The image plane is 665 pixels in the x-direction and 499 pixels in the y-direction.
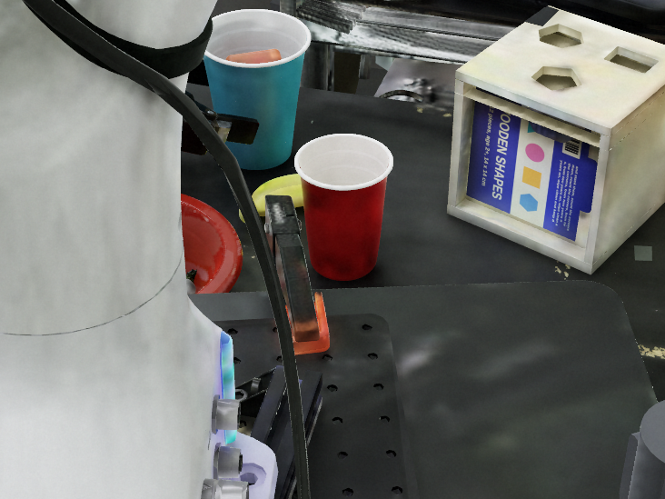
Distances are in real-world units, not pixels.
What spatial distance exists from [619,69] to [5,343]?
719 millimetres

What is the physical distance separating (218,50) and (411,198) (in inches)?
8.26

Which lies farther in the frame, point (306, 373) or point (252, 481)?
point (306, 373)

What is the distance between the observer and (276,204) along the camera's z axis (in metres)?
0.903

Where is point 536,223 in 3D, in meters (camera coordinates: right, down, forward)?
(0.166, -0.021, 1.247)

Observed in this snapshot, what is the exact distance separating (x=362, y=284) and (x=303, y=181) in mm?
101

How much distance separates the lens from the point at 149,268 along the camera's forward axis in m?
0.612

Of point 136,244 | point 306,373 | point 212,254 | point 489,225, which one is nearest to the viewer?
point 136,244

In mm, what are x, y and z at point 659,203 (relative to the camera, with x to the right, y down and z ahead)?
(275, -39, 1288)

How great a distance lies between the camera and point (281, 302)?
60.0 cm

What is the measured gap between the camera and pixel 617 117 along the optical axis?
1.148 meters

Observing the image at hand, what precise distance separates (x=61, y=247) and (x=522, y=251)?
0.714m

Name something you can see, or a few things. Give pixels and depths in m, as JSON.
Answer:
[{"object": "wooden shape sorter box", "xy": [531, 201], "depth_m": 1.239}, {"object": "red cup", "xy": [357, 207], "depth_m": 1.162}]

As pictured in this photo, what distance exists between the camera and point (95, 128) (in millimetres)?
557

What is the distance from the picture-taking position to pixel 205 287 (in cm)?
112.4

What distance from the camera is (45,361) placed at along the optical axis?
609mm

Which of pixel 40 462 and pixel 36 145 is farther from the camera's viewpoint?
pixel 40 462

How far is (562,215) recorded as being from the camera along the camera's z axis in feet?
4.023
